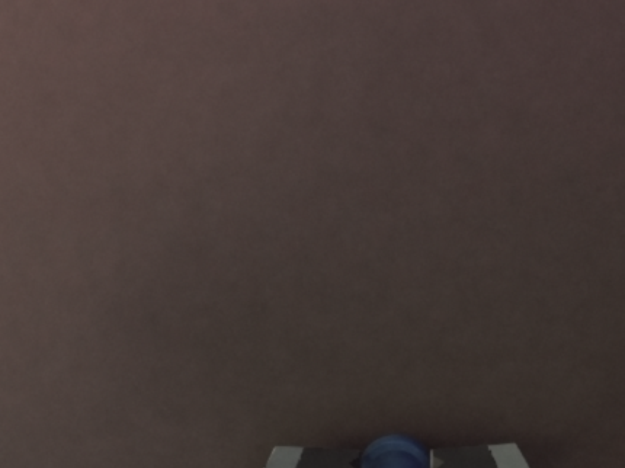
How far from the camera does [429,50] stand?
3.48 inches

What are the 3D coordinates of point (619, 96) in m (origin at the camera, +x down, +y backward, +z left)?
(-0.026, -0.083, -0.059)

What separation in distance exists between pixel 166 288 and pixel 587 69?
0.303 feet

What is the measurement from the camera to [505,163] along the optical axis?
0.087 m

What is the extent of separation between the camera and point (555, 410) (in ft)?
0.286

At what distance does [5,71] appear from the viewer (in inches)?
4.08

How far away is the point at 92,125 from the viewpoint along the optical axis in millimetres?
100

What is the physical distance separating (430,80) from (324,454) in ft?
0.223

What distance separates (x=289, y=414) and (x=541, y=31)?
0.089m

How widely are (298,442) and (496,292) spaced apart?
0.157 feet

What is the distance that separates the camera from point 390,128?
9.0 cm

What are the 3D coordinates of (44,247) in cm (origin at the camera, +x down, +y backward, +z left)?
(0.4, -10.2, 5.9)

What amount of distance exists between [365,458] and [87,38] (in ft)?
0.337

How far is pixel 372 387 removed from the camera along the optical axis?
92 millimetres

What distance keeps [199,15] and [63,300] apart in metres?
0.066

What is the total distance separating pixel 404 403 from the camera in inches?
3.61

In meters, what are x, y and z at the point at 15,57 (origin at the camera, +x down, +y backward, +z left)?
(-0.039, -0.103, 0.072)

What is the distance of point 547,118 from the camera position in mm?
85
